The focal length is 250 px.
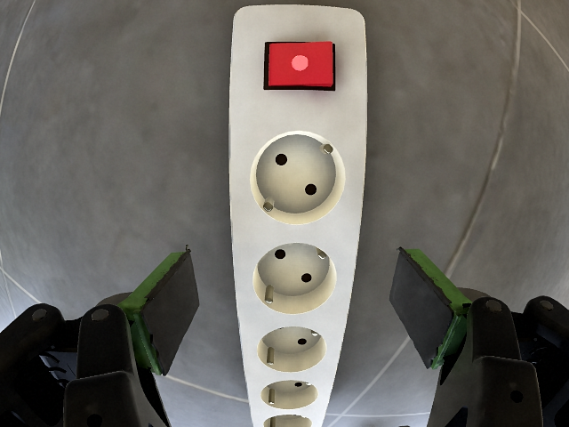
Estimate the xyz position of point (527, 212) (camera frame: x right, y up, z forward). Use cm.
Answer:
(19.4, 0.1, 13.4)

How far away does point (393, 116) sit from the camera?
0.394ft

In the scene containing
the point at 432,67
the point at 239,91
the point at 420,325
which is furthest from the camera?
the point at 432,67

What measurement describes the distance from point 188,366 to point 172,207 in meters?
0.131

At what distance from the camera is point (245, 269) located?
0.340 feet

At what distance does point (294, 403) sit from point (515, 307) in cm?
22.2

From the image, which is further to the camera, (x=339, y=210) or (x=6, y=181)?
(x=6, y=181)

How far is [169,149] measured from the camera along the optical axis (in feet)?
0.408

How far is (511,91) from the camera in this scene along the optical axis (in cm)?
11.1

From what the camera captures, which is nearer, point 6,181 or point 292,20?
point 292,20

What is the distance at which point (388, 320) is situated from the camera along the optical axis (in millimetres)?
154

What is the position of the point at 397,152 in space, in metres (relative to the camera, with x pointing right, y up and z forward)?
(0.062, 0.033, 0.125)

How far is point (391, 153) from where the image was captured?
0.125 m

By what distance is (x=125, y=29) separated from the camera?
10.3 centimetres

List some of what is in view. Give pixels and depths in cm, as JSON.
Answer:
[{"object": "white power strip", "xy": [324, 159], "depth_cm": 10.6}]

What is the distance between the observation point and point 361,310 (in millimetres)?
151

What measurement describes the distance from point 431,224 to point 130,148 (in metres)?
0.185

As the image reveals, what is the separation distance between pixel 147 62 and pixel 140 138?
0.045 metres
